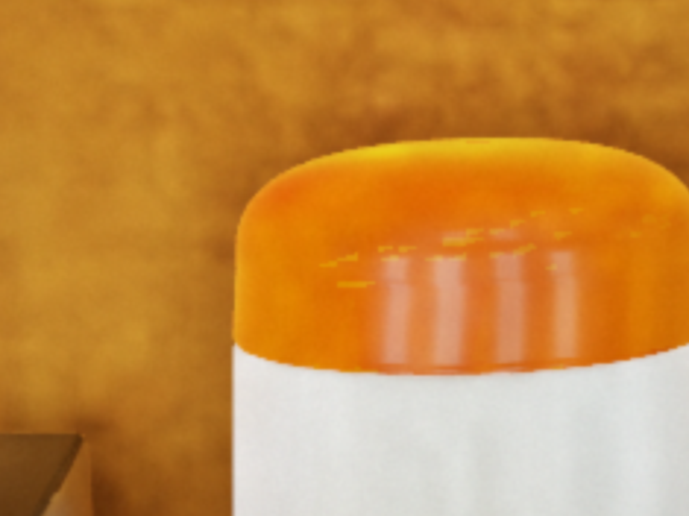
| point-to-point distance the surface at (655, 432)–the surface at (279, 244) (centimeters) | 2.4 |
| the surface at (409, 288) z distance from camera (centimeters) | 9.2 |
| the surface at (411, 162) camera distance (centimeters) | 9.7 |
